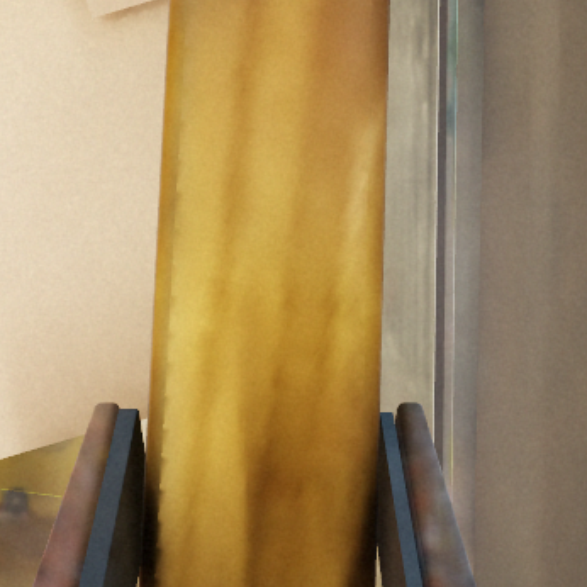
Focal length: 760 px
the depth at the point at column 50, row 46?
16.1 cm
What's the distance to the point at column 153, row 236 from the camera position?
17.1 cm
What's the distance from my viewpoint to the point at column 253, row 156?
10.6 cm
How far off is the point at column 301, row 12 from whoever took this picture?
10.2 cm
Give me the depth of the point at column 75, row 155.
16.6 cm
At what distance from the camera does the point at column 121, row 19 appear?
16.0 cm
